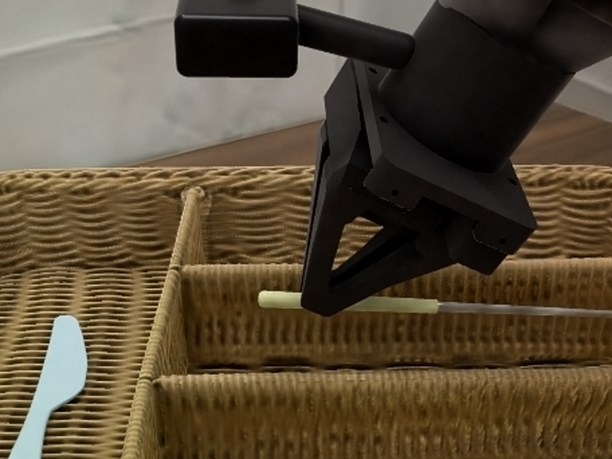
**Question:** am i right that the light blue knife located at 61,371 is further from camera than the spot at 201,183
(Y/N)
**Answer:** N

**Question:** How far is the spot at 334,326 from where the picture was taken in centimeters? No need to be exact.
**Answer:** approximately 45 cm

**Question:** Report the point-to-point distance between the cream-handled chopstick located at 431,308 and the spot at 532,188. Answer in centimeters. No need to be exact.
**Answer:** approximately 16 cm

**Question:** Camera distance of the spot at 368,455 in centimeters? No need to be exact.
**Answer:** approximately 38 cm

